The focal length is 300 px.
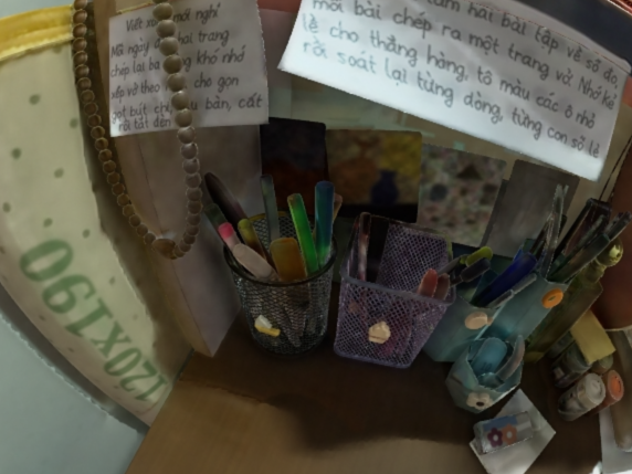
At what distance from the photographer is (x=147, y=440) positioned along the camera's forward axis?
6.67 inches

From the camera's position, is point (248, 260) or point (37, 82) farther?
point (248, 260)

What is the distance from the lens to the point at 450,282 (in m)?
0.182

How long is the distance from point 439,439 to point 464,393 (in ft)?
0.139

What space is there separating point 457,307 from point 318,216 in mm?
127

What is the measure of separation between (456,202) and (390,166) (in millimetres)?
63

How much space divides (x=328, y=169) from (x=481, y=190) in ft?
0.413

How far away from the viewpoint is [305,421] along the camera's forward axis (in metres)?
0.201

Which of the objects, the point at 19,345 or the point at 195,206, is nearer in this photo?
the point at 195,206

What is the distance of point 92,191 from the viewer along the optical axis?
0.120 m

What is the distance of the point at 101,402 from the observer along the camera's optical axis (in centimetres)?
27.2

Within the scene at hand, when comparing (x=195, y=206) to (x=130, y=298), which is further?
(x=130, y=298)

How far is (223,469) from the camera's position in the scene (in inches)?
6.47

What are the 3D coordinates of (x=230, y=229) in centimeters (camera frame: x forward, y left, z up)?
(17.4, 5.1, 0.5)

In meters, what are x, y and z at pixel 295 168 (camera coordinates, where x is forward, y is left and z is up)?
(0.246, 0.017, 0.057)

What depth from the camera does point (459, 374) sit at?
20.8 centimetres

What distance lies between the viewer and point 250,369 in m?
0.233
